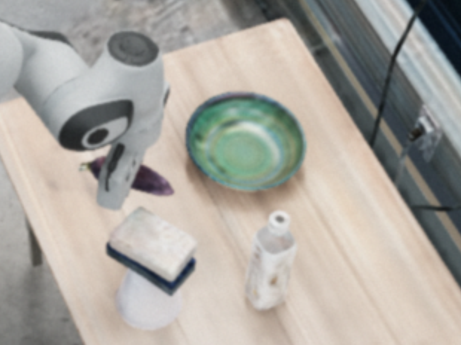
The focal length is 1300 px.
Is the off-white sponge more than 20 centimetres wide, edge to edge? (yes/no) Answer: no
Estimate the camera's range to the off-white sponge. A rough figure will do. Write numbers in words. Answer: one hundred ninety-five centimetres
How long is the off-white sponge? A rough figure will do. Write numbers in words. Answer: twelve centimetres
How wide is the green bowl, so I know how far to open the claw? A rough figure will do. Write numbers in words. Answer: twenty-one centimetres
